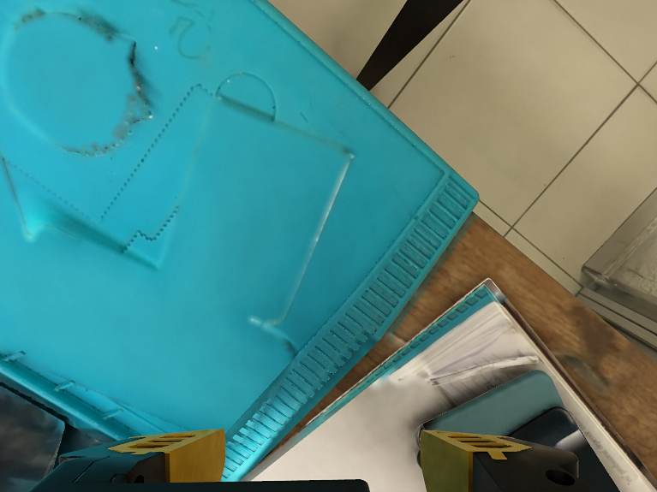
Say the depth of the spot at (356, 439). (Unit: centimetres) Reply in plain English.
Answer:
In this image, the depth of the spot at (356, 439) is roughly 22.5 cm.
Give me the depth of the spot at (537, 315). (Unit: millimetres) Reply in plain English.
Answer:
The spot at (537, 315) is at a depth of 231 mm.
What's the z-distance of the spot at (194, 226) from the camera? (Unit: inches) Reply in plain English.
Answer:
The camera is separated from the spot at (194, 226) by 8.1 in.
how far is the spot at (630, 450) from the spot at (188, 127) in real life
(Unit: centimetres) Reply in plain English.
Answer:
The distance separating the spot at (188, 127) and the spot at (630, 450) is roughly 33.1 cm.
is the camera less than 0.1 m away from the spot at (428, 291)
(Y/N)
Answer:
N.
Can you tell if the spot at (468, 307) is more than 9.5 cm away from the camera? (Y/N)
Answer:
Y.
